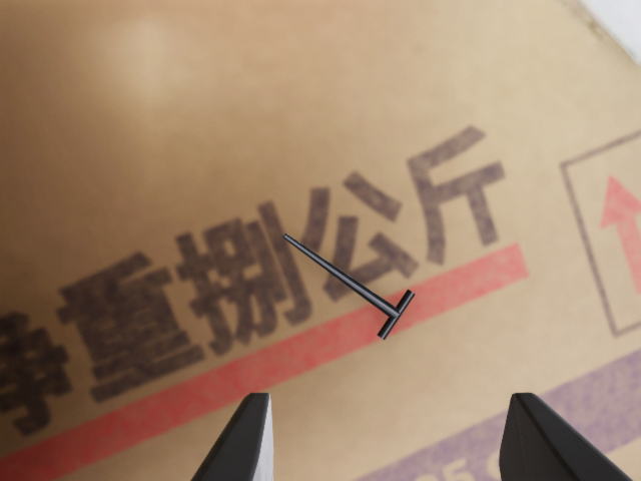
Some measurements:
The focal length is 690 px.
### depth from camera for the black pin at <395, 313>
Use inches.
About 13.6 in

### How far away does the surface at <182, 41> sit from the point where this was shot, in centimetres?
About 31.9 cm

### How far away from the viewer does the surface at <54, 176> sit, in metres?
About 0.315 m

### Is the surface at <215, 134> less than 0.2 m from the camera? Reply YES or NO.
NO

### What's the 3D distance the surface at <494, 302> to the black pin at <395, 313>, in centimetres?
About 5.6 cm

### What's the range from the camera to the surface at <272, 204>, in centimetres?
About 33.5 cm

